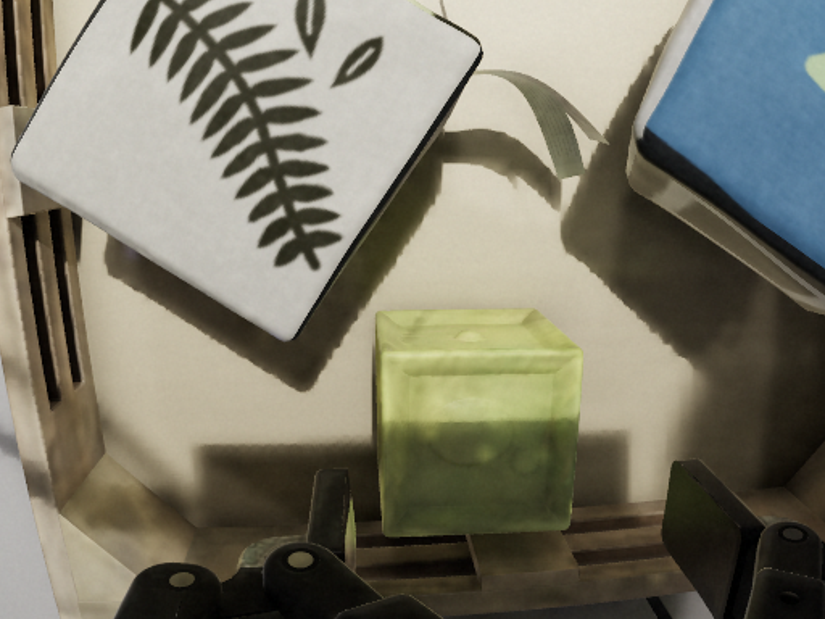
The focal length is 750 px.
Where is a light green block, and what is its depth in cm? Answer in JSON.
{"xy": [443, 381], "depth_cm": 19.3}
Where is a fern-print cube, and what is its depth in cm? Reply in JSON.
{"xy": [284, 54], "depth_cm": 14.2}
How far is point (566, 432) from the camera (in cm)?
19.3
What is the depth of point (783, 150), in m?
0.138
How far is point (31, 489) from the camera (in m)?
0.210
